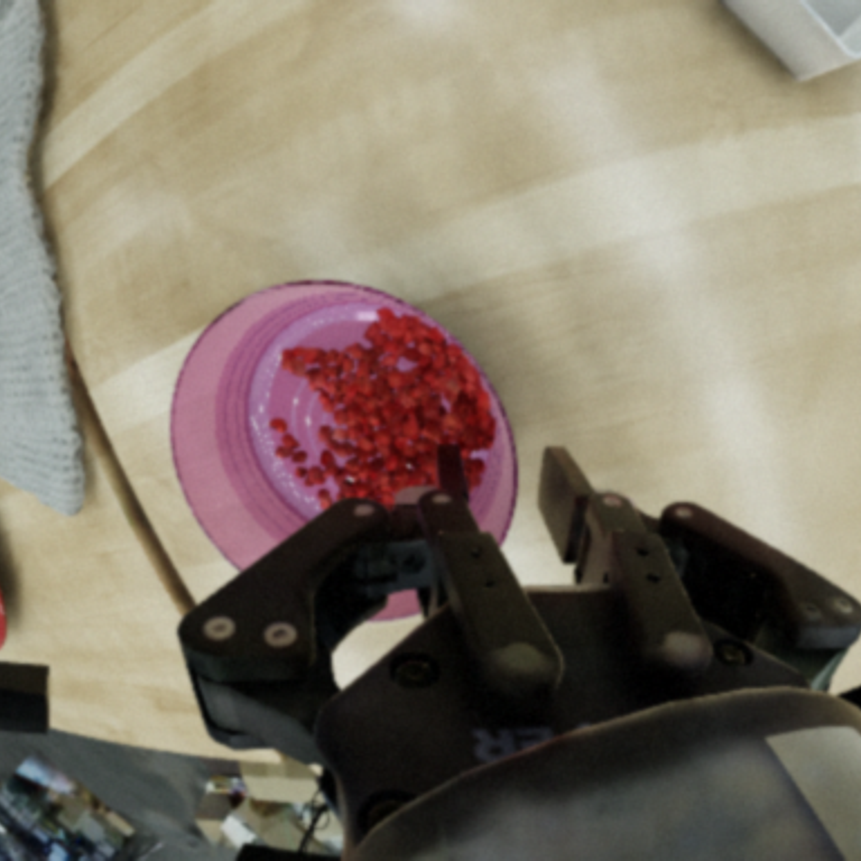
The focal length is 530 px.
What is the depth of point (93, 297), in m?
0.214
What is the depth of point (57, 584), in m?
0.294
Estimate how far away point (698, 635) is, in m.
0.071
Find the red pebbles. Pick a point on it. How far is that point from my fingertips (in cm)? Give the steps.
Where the fingertips would meet: at (497, 474), depth ~ 17.1 cm
Red pebbles: at (411, 323), depth ~ 17.5 cm
Ahead = object depth - fingertip depth = 17.5 - 17.1 = 0.4 cm
Right of the fingertips ~ -2.8 cm
Down from the fingertips ~ -5.0 cm
Total distance = sqrt(ahead**2 + right**2 + down**2) = sqrt(0.4**2 + (-2.8)**2 + (-5.0)**2) = 5.7 cm
